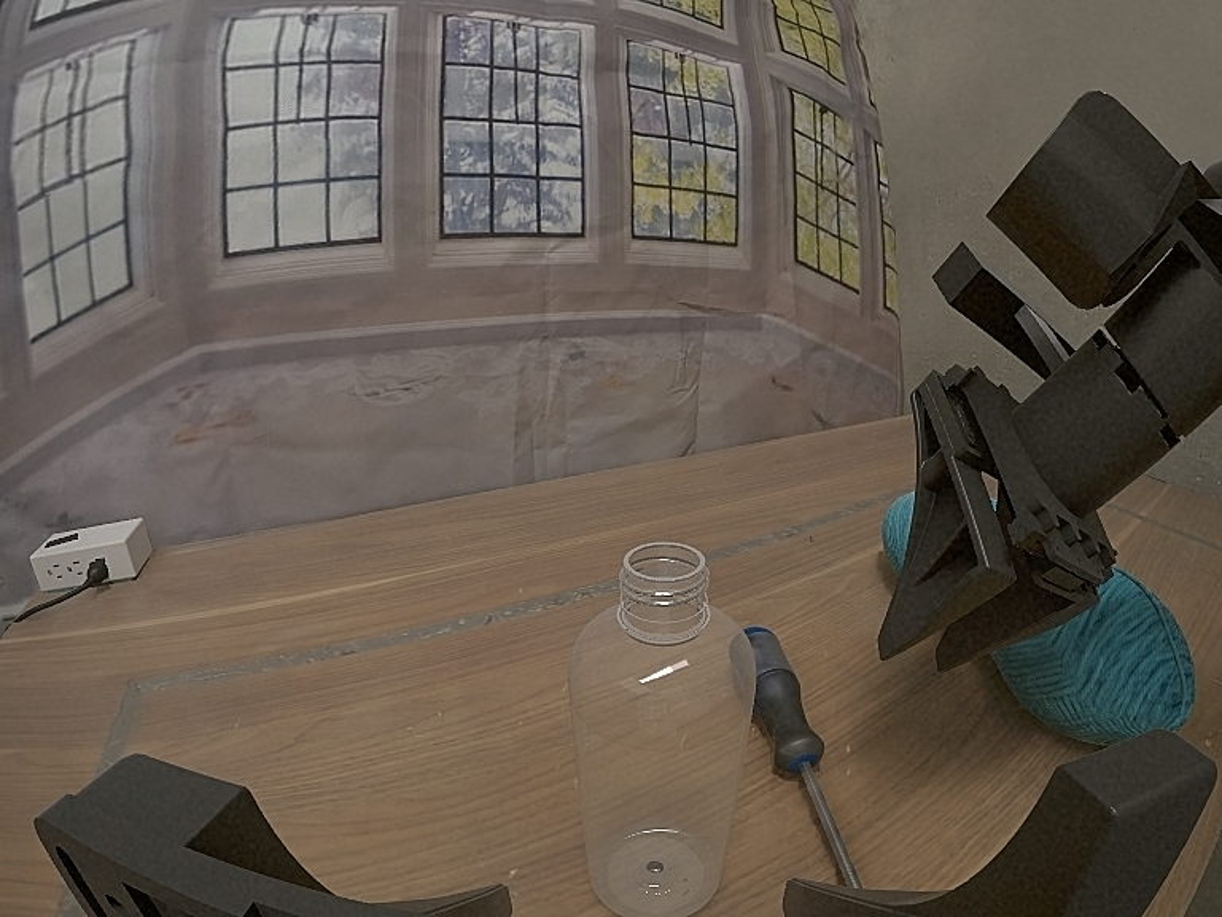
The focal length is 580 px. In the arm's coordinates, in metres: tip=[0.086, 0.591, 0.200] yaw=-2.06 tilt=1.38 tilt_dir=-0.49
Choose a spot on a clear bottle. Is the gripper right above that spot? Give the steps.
Clear bottle: pixel (653, 693)
Where the gripper would land: below the image
Offset right in the image ≈ 0.001 m
Offset up in the image ≈ 0.045 m
Image right, in the arm's axes = (cos(yaw), sin(yaw)) = (cos(-2.06), sin(-2.06)) = (-0.470, -0.883)
Image up, in the arm's axes = (-sin(yaw), cos(yaw)) = (0.883, -0.470)
Move = offset right · image right + offset up · image up = 0.001 · (-0.470, -0.883) + 0.045 · (0.883, -0.470) = (0.039, -0.022) m
Target = tip + move = (0.086, 0.591) + (0.039, -0.022) = (0.125, 0.569) m
Length of the move = √(0.039² + (-0.022)²) = 0.045 m
Lined up (within 0.02 m)? 0.045 ≥ 0.02, so no
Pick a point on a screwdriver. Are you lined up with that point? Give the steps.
Screwdriver: pixel (802, 739)
Where the gripper would land: below the image
Offset right in the image ≈ 0.083 m
Offset up in the image ≈ 0.131 m
Image right, in the arm's axes = (cos(yaw), sin(yaw)) = (cos(-2.06), sin(-2.06)) = (-0.470, -0.883)
Image up, in the arm's axes = (-sin(yaw), cos(yaw)) = (0.883, -0.470)
Move = offset right · image right + offset up · image up = 0.083 · (-0.470, -0.883) + 0.131 · (0.883, -0.470) = (0.077, -0.135) m
Target = tip + move = (0.086, 0.591) + (0.077, -0.135) = (0.163, 0.456) m
Length of the move = √(0.077² + (-0.135)²) = 0.155 m
Lined up (within 0.02 m)? 0.155 ≥ 0.02, so no
